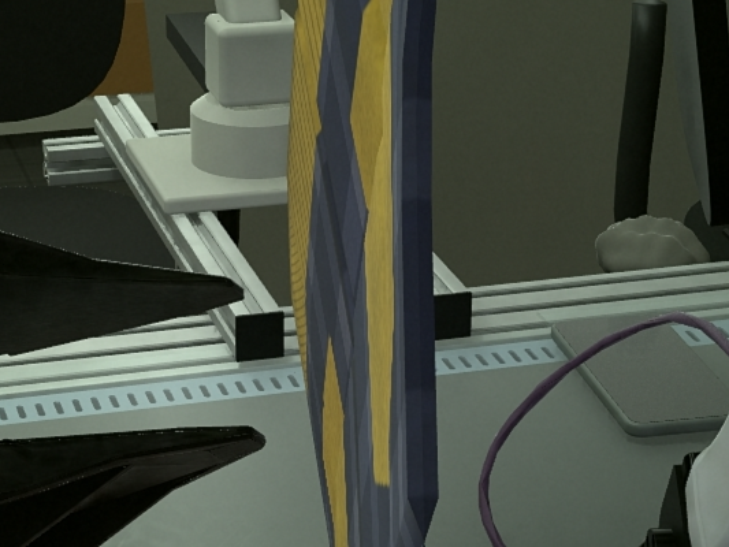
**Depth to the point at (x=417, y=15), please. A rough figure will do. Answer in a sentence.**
The point at (x=417, y=15) has a depth from the camera of 0.3 m.

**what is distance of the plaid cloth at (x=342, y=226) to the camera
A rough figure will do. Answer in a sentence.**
The z-distance from the camera to the plaid cloth at (x=342, y=226) is 0.4 m.

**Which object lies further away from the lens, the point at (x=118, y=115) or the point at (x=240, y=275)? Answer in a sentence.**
Of the pair the point at (x=118, y=115) and the point at (x=240, y=275), the one farther out is the point at (x=118, y=115).

